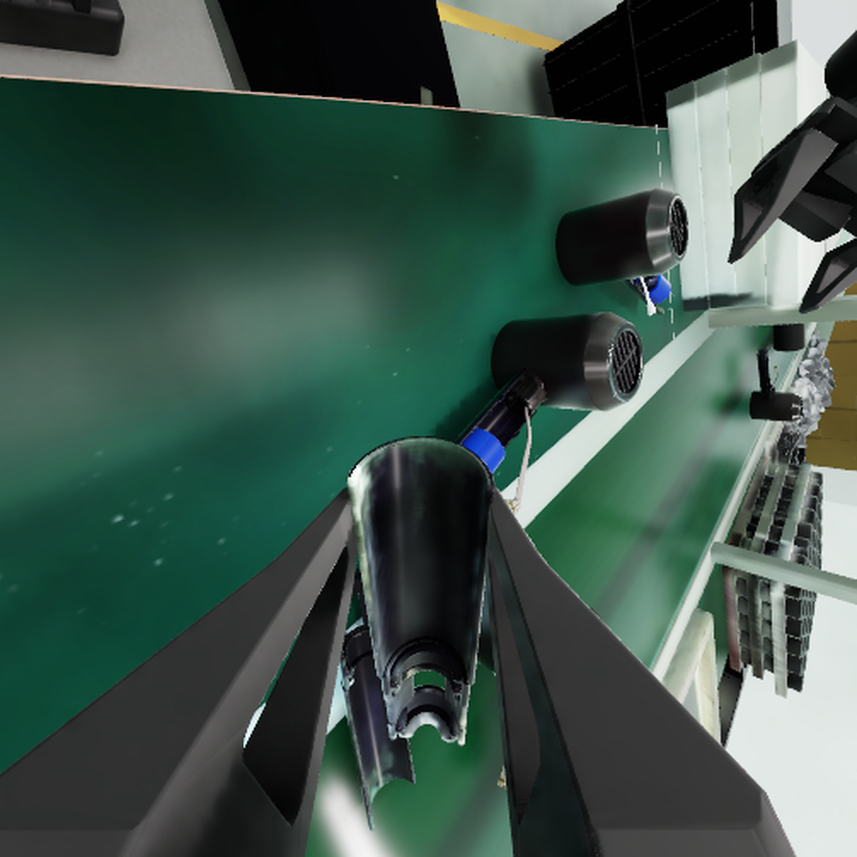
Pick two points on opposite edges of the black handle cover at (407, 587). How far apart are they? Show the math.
True span ≈ 3.5 cm
Edge pixels: (363, 584), (483, 593)
Apparent span = √((483 − 363)² + (593 − 584)²) = 120 px
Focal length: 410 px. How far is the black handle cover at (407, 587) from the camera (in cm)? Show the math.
Distance = focal length × true span ÷ apparent span = 410 × 3.5 ÷ 120 = 12.0 cm
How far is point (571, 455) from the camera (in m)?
0.436
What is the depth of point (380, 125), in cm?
25.9
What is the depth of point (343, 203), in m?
0.243
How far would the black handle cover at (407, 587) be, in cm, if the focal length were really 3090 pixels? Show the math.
Distance = focal length × true span ÷ apparent span = 3090 × 3.5 ÷ 120 = 90.1 cm
